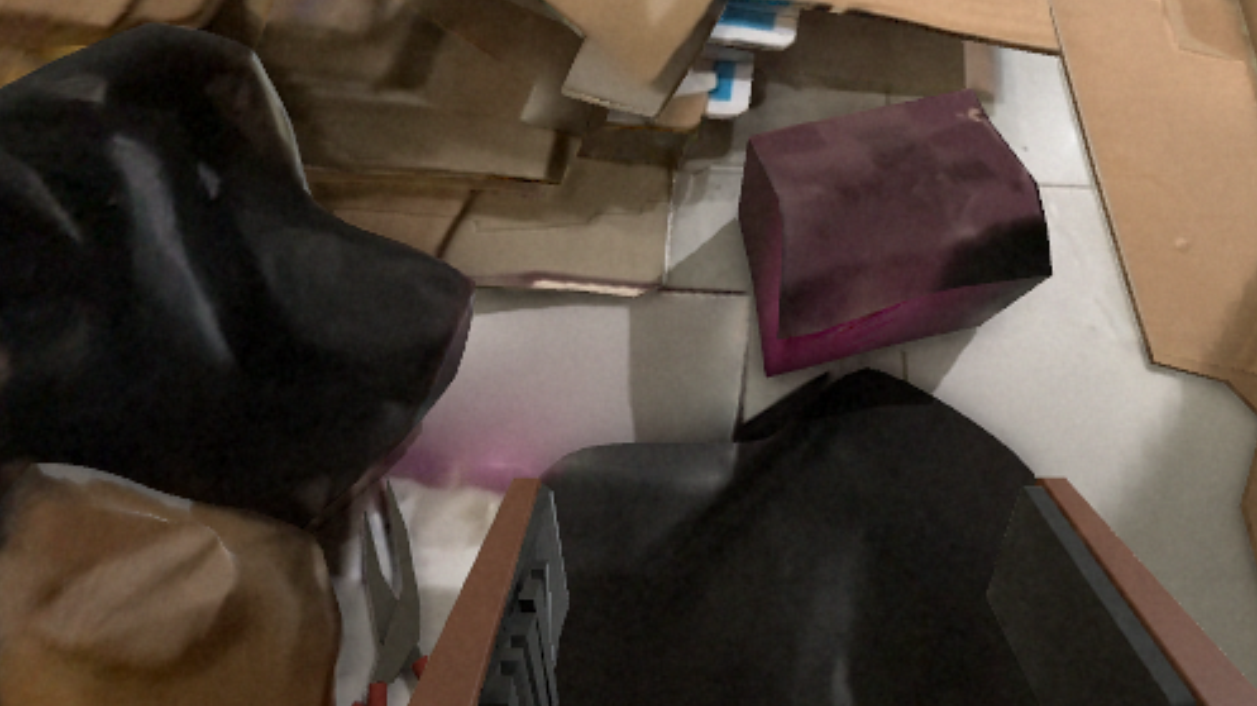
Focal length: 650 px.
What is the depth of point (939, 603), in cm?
31.8
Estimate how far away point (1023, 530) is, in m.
0.10
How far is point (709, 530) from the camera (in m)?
0.34
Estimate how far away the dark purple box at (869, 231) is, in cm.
33.8
